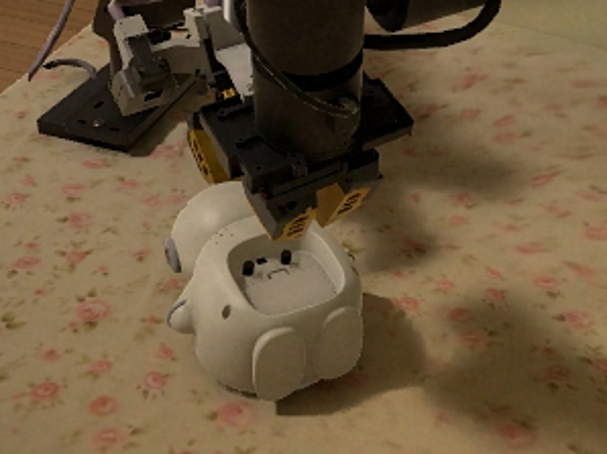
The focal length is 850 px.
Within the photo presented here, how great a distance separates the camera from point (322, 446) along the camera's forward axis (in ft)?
1.839

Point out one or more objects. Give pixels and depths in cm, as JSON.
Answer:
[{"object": "white rounded toy", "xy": [210, 222], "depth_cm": 62.1}]

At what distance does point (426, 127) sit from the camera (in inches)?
35.17

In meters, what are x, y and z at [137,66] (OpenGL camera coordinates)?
(-0.122, 0.120, -0.637)

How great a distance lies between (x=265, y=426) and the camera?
0.574m

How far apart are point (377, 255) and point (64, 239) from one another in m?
0.266

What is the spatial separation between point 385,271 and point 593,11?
2.101 ft

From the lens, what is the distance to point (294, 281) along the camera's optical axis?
586 mm

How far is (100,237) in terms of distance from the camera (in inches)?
29.11

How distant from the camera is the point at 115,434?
56.8cm

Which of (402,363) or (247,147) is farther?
(402,363)

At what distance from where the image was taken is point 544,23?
109.8cm

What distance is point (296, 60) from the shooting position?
0.395 m

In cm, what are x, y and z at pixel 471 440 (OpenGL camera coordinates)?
(11.3, -14.2, -56.3)

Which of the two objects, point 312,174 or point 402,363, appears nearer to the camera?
point 312,174

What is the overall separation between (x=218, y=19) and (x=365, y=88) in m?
0.095

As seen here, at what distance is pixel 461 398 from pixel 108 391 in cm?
24.4
